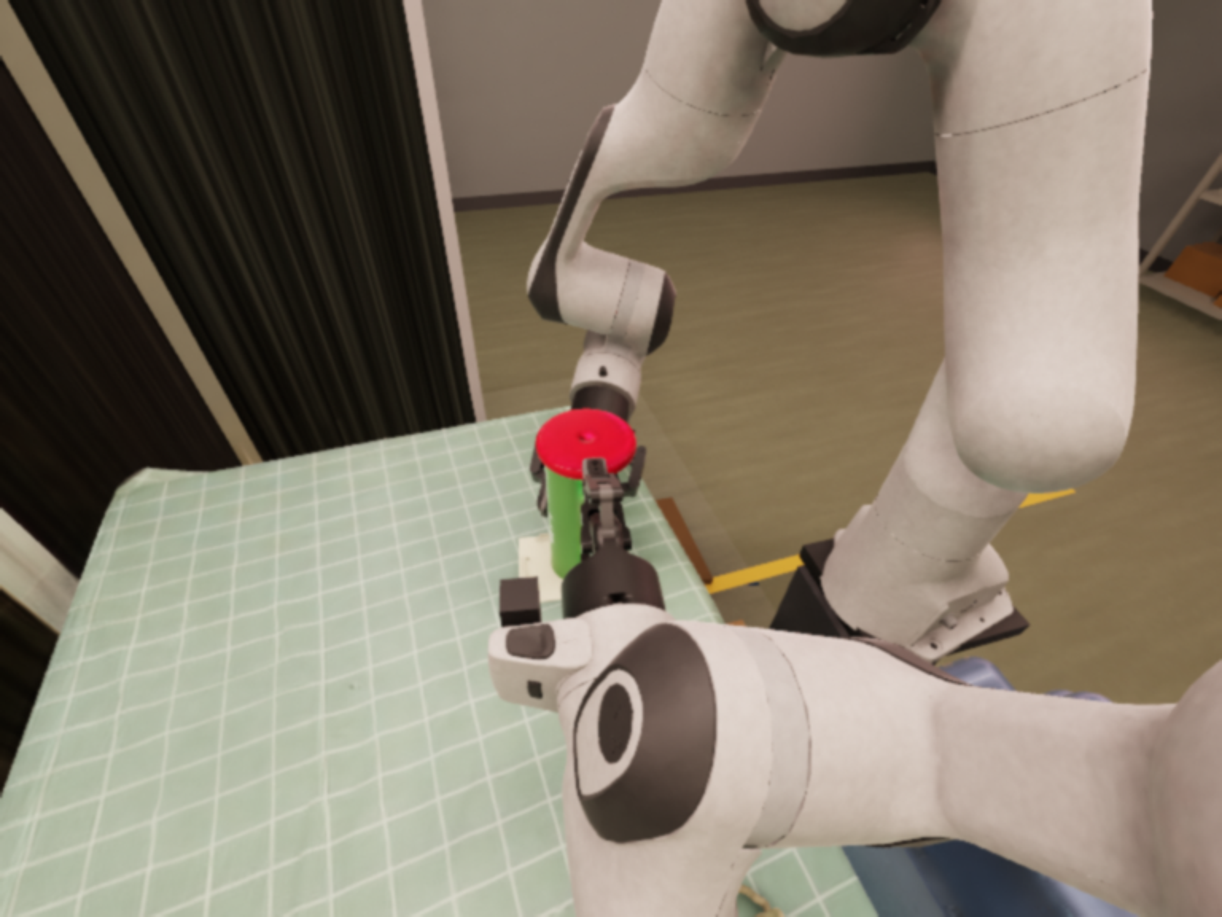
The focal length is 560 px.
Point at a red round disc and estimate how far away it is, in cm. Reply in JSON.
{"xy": [583, 433], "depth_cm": 54.5}
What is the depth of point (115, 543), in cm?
71.1
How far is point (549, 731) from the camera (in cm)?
56.5
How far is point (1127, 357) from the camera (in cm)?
36.1
